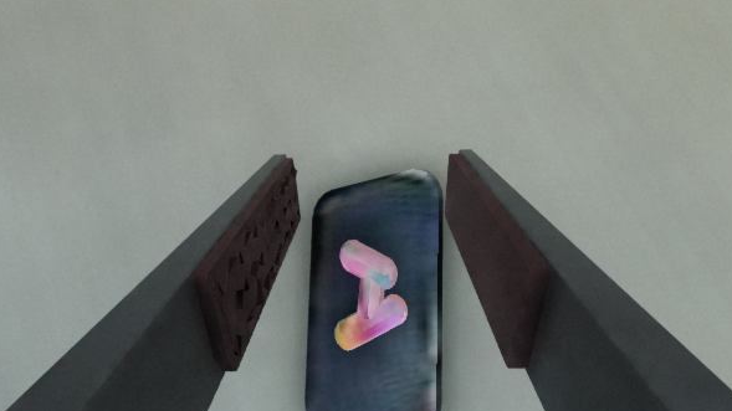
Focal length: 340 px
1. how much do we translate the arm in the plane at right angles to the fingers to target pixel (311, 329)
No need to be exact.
Left: 1 inch, then down: 3 inches
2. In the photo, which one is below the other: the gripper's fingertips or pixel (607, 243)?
Pixel (607, 243)
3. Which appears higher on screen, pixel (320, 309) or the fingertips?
The fingertips
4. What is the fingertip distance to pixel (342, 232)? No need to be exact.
2 inches
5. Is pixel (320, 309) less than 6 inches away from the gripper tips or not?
Yes
